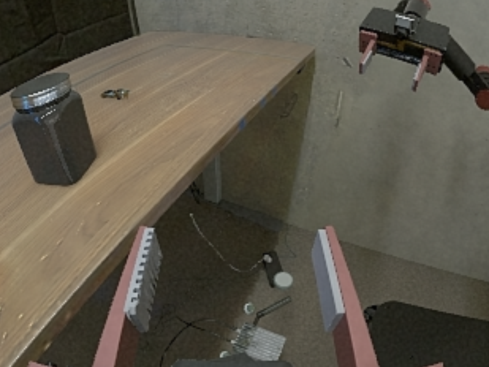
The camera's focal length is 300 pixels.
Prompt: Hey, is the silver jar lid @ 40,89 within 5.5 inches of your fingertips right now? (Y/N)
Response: N

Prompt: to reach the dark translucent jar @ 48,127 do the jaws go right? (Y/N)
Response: N

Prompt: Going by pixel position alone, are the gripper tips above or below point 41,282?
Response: above

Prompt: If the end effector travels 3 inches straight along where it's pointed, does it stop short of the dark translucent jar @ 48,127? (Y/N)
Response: Y

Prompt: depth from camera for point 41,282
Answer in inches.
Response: 9.4

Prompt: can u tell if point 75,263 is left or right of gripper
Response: left

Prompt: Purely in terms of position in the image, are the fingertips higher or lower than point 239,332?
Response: higher

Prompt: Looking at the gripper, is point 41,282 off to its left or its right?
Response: left

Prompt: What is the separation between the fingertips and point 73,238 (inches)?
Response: 9.4

